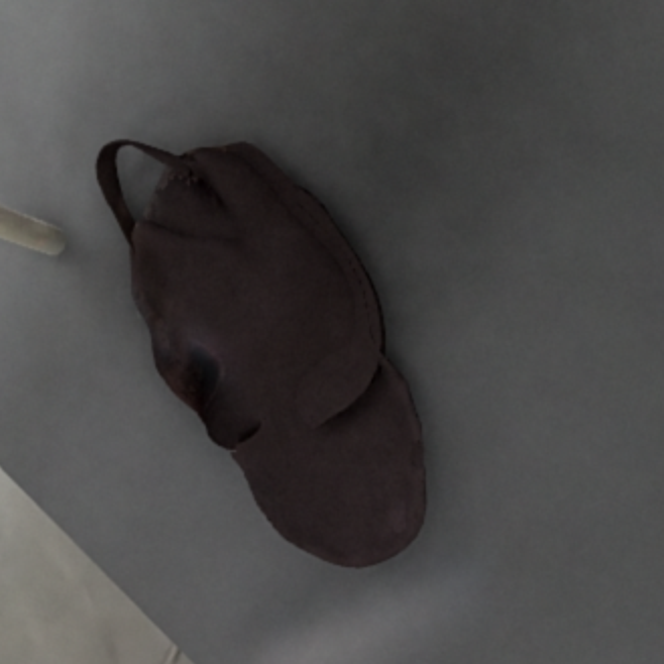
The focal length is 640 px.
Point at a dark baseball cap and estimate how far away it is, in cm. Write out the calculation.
Location: (273, 273)
Opposite edges: (204, 147), (347, 566)
Span in the image = sqrt((347 - 204)^2 + (566 - 147)^2) = 443 px
Real span ≈ 26.9 cm
Depth = focal length * real span / span in the image = 640 * 26.9 / 443 = 38.9 cm
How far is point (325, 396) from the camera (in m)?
0.383
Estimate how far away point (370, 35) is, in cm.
39.9
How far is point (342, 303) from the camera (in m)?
0.378
